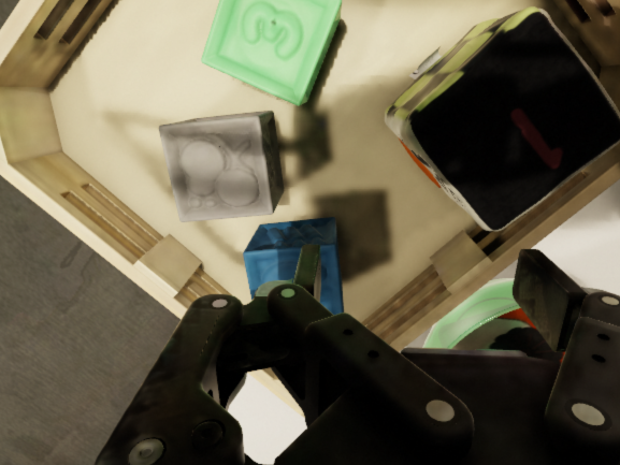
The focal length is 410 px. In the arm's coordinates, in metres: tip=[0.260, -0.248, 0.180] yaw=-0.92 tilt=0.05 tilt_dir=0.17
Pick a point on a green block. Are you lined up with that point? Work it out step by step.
Green block: at (285, 54)
Where the gripper would land: (382, 194)
Gap right in the picture ≈ -0.059 m
Gap up in the picture ≈ 0.084 m
Picture right, in the arm's axes = (cos(yaw), sin(yaw)) = (cos(-0.92), sin(-0.92)) = (0.606, -0.796)
Picture up, in the arm's axes = (-sin(yaw), cos(yaw)) = (0.796, 0.606)
Move = gap right × picture right + gap up × picture up = -0.059 × (0.606, -0.796) + 0.084 × (0.796, 0.606) = (0.031, 0.098) m
New position = tip + move = (0.260, -0.248) + (0.031, 0.098) = (0.291, -0.150) m
Length of the move = √(0.031² + 0.098²) = 0.103 m
Lined up (within 0.02 m)? 0.103 ≥ 0.02, so no
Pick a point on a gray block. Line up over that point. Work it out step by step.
Gray block: at (236, 154)
Where the gripper would land: (382, 194)
Gap right in the picture ≈ -0.086 m
Gap up in the picture ≈ 0.034 m
Picture right, in the arm's axes = (cos(yaw), sin(yaw)) = (cos(-0.92), sin(-0.92)) = (0.606, -0.796)
Picture up, in the arm's axes = (-sin(yaw), cos(yaw)) = (0.796, 0.606)
Move = gap right × picture right + gap up × picture up = -0.086 × (0.606, -0.796) + 0.034 × (0.796, 0.606) = (-0.025, 0.089) m
New position = tip + move = (0.260, -0.248) + (-0.025, 0.089) = (0.235, -0.159) m
Length of the move = √((-0.025)² + 0.089²) = 0.092 m
Lined up before the move (within 0.02 m)? 0.092 ≥ 0.02, so no
